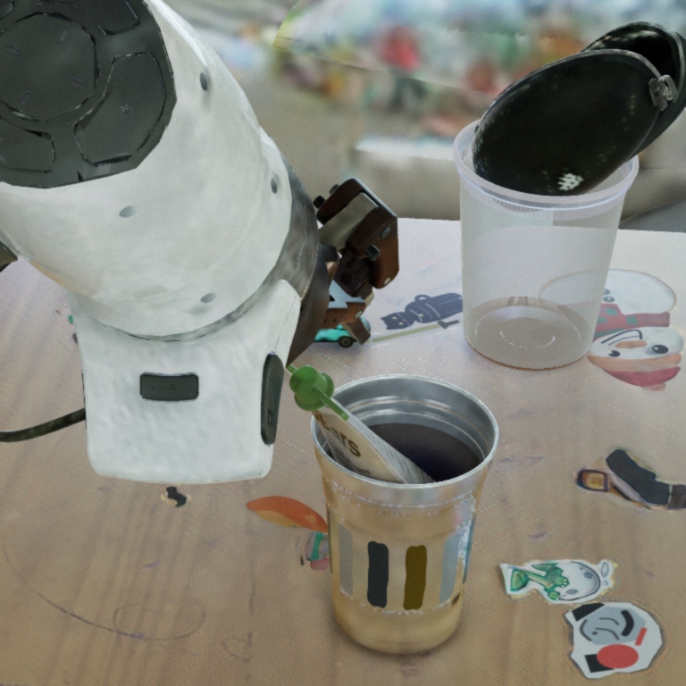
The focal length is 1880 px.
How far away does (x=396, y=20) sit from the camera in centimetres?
237.0

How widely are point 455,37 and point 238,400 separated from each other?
1.74m

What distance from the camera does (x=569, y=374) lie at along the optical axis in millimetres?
1220

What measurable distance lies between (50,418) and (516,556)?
12.10 inches

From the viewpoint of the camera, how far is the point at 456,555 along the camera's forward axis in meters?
0.96

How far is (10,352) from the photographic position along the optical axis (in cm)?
122.8

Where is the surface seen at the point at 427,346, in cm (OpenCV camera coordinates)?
(5.6, 0.2, 124.5)

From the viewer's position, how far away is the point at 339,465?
3.035 feet

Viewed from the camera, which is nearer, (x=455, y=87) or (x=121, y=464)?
(x=121, y=464)

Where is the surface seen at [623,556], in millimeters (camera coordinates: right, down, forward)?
(160, 121, 1066)

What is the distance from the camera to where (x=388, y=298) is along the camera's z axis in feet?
4.25

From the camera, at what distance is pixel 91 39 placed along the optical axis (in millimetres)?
536

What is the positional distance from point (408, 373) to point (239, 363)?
57.0 centimetres

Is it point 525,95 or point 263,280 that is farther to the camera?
point 525,95

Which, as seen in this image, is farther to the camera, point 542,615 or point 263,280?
point 542,615

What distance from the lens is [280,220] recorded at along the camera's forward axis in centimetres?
63.9
